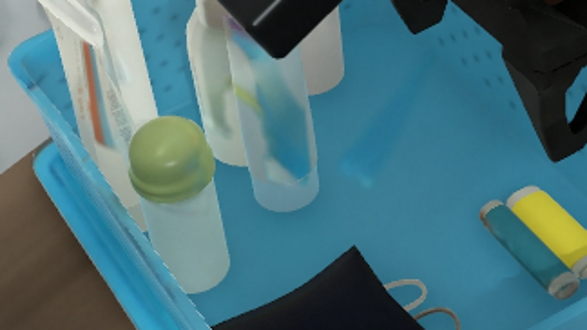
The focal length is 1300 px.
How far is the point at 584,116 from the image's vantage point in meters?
0.47

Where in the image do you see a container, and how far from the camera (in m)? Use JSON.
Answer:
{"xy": [171, 153], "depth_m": 0.561}

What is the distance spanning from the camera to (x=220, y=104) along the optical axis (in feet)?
2.12

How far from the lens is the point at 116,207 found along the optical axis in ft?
1.85

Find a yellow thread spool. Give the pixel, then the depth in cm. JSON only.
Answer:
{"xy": [537, 211], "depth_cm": 62.2}

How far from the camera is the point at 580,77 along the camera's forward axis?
0.61 metres

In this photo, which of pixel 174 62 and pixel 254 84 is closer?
pixel 254 84

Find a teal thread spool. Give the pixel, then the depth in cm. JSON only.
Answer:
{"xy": [558, 278], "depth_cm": 59.0}

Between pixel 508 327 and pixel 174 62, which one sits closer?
pixel 508 327

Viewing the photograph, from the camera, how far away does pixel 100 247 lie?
64.1 cm

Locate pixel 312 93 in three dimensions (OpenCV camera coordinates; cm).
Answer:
(1.0, -3.9, 70.8)

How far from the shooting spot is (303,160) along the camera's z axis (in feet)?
2.07

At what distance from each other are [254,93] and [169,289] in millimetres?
118

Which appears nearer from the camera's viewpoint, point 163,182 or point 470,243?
point 163,182

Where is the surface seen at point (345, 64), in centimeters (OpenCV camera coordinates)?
(2.9, -5.6, 72.7)

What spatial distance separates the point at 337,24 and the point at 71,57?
0.16 metres

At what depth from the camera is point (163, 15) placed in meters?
0.68

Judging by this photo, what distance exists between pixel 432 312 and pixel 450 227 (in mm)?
55

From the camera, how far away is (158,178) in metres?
0.56

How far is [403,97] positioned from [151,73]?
136 millimetres

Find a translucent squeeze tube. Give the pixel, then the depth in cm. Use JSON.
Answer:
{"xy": [259, 87], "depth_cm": 60.1}
